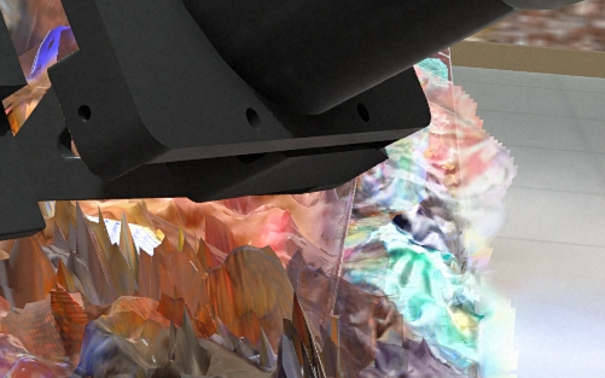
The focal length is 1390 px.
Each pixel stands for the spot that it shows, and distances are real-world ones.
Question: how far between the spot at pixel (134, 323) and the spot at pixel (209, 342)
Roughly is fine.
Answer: 3 cm.

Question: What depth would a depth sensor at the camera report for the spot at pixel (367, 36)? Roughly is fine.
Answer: 22 cm.

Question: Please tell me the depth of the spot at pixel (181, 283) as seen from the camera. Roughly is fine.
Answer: 60 cm.

